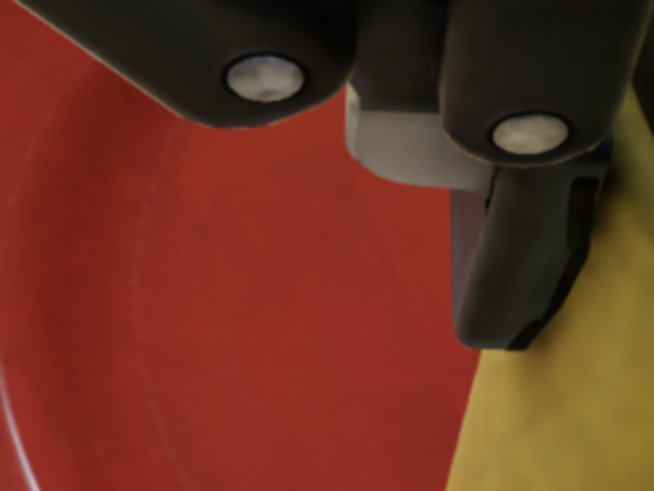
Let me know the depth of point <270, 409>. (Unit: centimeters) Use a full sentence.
From the viewpoint of this photo, point <270, 409> is 29 cm away.
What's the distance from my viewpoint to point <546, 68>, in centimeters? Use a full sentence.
In this image, the depth of point <546, 68> is roughly 12 cm.
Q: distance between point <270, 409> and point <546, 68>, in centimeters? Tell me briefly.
Straight-line distance, point <270, 409> to point <546, 68>: 17 cm.
